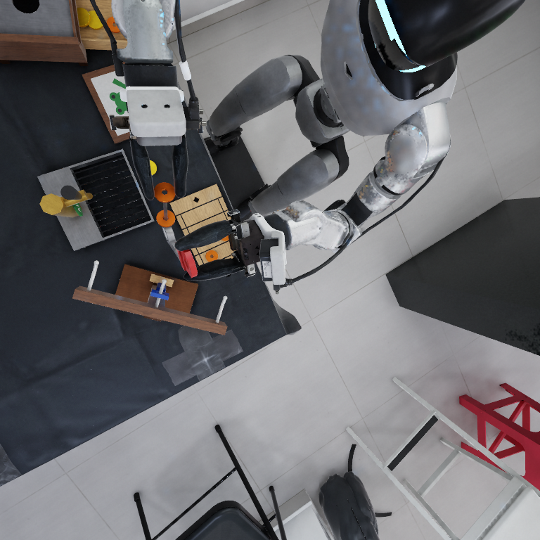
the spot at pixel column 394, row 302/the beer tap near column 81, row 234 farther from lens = spot at pixel column 394, row 302
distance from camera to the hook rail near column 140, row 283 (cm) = 72
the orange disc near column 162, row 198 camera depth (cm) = 44
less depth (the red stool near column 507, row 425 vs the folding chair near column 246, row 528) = folding chair
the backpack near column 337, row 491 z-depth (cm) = 166
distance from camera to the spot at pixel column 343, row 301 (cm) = 172
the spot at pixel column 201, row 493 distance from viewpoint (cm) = 164
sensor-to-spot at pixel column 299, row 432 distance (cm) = 174
